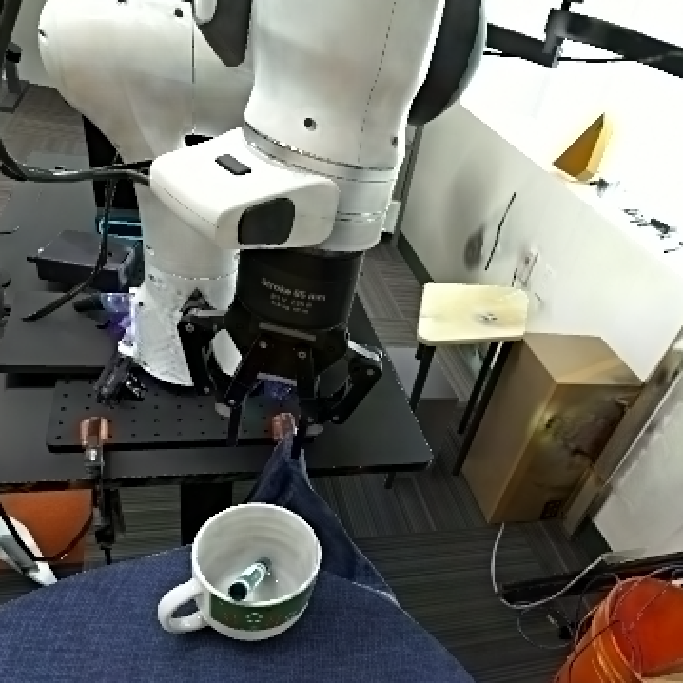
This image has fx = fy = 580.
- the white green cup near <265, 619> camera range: 49 centimetres
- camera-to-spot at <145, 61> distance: 58 centimetres
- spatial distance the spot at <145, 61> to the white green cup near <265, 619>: 51 centimetres
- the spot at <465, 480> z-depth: 184 centimetres
